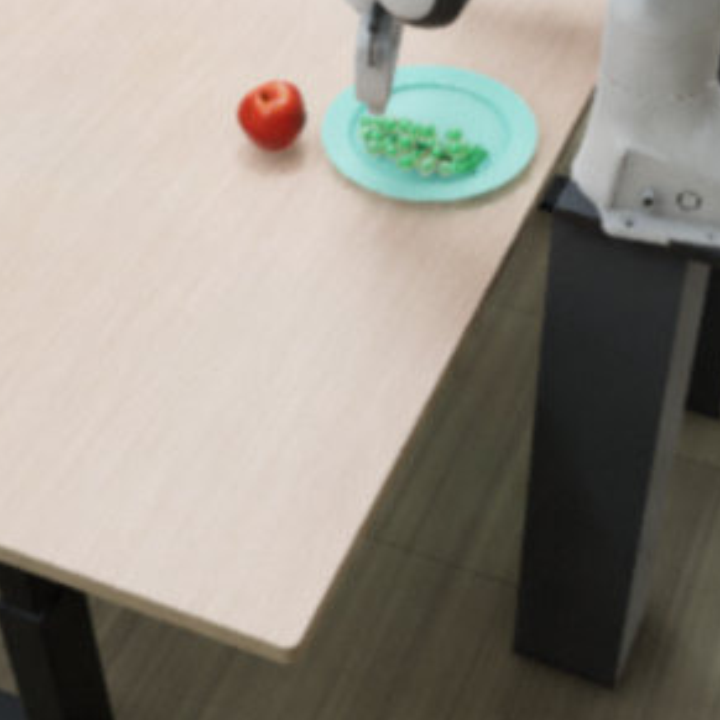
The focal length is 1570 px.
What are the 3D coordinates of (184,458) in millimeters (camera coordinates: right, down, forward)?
(-158, 88, 1448)

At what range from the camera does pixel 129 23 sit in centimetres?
191.7

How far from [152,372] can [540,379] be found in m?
0.434

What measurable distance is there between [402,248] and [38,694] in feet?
2.136

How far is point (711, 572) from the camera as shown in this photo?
2.170m

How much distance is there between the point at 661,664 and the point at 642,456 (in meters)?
0.471

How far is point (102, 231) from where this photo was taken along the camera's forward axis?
1.659 m

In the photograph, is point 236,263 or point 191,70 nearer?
point 236,263

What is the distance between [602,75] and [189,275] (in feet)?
1.549

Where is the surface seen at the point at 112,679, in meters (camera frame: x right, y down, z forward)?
(-0.315, 0.406, 2.080)

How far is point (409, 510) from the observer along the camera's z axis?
2252 millimetres

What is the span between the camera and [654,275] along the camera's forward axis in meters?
1.524

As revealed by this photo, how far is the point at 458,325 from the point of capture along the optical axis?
1.557 m

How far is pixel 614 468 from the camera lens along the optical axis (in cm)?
174.9

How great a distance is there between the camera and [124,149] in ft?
5.743

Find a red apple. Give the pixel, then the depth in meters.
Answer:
[270,102], 1.692 meters

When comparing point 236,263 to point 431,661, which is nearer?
point 236,263
